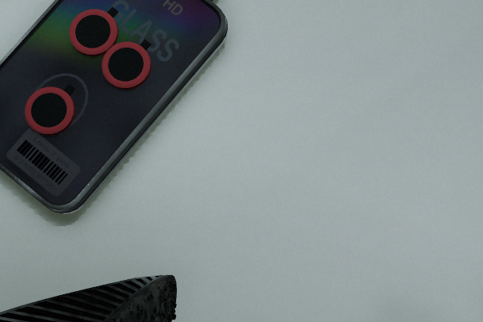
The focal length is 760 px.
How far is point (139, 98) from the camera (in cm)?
26.5
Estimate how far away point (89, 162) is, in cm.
26.1
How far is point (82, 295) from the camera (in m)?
0.164
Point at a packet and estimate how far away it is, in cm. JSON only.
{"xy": [28, 101], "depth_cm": 26.3}
